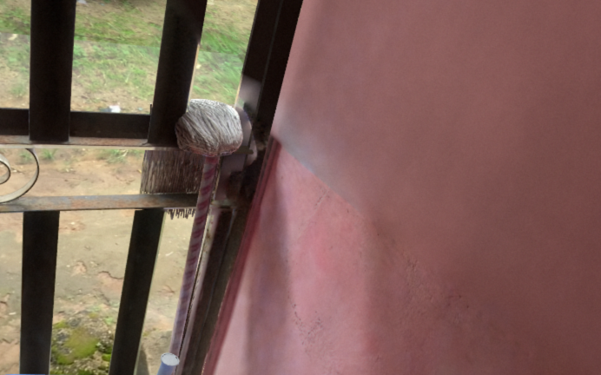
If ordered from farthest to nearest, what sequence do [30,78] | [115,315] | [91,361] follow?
[115,315], [91,361], [30,78]

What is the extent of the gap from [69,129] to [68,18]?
0.148 metres

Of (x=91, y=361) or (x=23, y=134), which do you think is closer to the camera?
(x=23, y=134)

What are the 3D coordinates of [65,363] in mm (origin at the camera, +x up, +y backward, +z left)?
(-642, -2152, 861)

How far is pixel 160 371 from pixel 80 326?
58.91 inches

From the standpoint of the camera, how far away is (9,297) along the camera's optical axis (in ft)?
7.915

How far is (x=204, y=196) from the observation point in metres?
0.864

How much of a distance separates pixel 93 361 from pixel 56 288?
48.3 cm

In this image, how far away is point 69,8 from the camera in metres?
0.680

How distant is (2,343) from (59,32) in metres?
1.922

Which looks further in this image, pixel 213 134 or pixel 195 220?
pixel 195 220

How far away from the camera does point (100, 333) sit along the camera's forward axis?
227.3 cm

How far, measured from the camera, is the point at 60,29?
2.266ft

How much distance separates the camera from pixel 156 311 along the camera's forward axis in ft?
8.106

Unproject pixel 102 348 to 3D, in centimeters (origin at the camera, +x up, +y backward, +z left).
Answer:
(-60.8, -222.5, 74.8)

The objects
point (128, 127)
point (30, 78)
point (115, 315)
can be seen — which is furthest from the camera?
point (115, 315)

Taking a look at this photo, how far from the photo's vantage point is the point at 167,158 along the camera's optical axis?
894 millimetres

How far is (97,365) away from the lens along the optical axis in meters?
2.171

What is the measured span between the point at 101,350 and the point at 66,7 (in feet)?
5.937

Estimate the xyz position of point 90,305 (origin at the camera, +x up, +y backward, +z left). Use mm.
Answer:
(-486, -2437, 869)

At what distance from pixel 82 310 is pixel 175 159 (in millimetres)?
1725

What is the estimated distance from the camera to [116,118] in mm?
810
